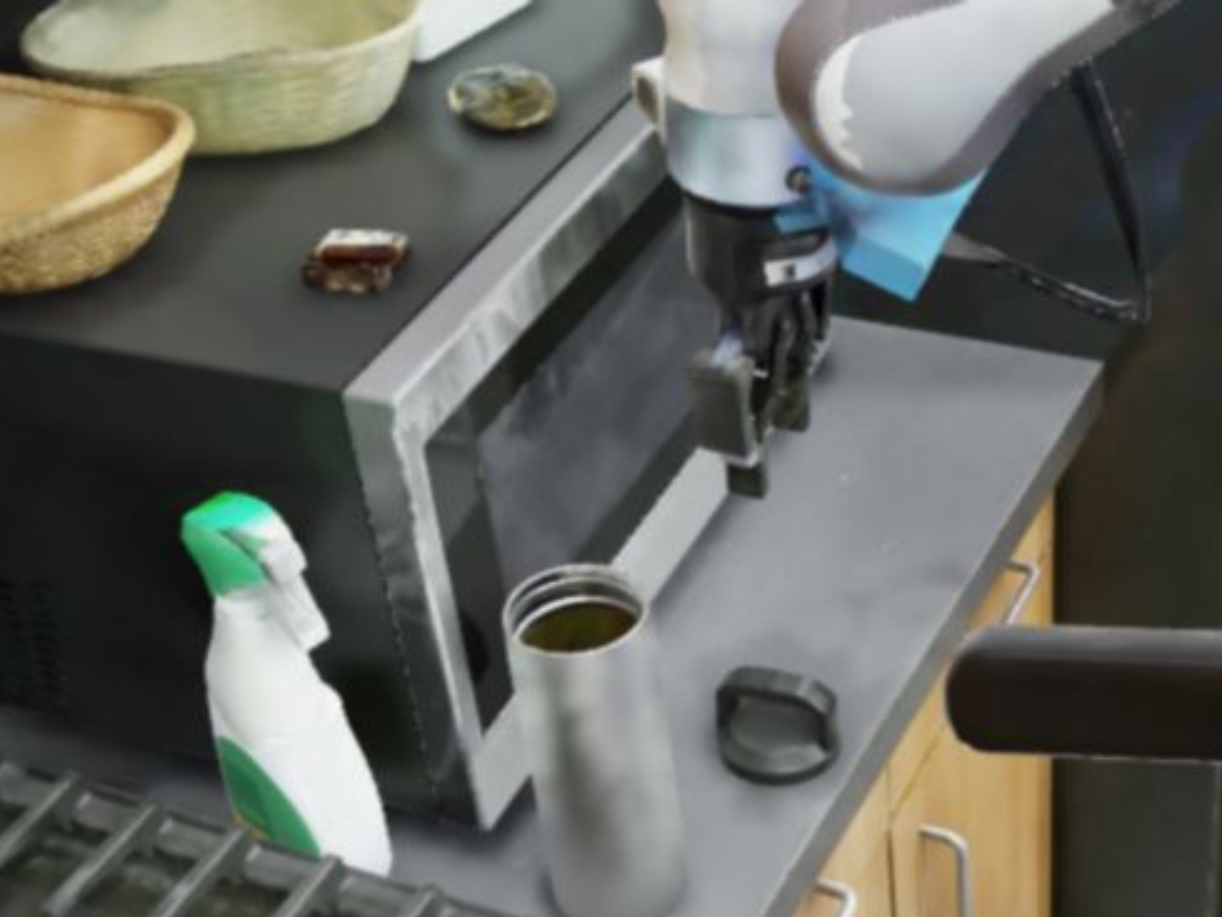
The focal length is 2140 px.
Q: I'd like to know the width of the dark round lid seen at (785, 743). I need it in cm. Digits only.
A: 7.5
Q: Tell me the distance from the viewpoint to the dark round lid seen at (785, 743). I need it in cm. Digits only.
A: 124.5
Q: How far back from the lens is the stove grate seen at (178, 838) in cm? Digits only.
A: 113.3
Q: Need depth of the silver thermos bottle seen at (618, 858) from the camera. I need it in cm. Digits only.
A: 112.6
